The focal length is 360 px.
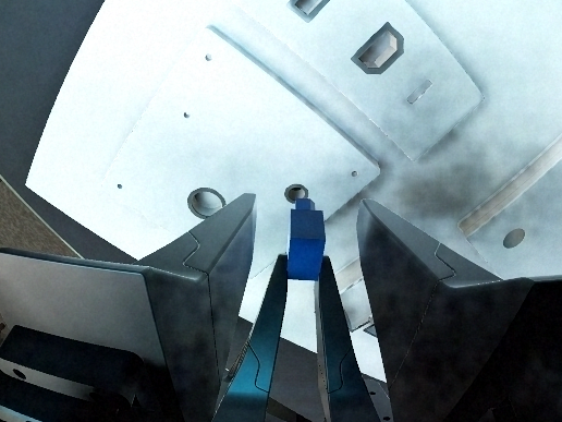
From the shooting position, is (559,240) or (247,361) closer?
(247,361)

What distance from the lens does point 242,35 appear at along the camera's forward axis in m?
0.145

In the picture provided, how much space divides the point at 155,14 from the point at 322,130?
0.312 ft

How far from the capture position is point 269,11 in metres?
0.131

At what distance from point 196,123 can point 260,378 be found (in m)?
0.115

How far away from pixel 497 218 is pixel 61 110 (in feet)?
0.847

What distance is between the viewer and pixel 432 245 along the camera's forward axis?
0.249 ft

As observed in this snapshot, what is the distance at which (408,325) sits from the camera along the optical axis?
72 mm

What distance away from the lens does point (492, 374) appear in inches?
1.84

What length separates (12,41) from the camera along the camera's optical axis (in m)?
0.144

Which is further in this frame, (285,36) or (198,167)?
(198,167)

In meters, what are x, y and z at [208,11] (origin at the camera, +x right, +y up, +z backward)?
(-0.031, 0.087, -0.138)

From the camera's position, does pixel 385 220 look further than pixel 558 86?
No

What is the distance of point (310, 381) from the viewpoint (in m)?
0.352

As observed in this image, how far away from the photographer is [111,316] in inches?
1.60

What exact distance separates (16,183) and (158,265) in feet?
0.718

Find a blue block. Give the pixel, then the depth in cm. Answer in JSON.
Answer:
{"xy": [298, 250], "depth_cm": 12.3}

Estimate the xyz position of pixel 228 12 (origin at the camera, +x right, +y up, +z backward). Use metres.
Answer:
(-0.022, 0.086, -0.138)
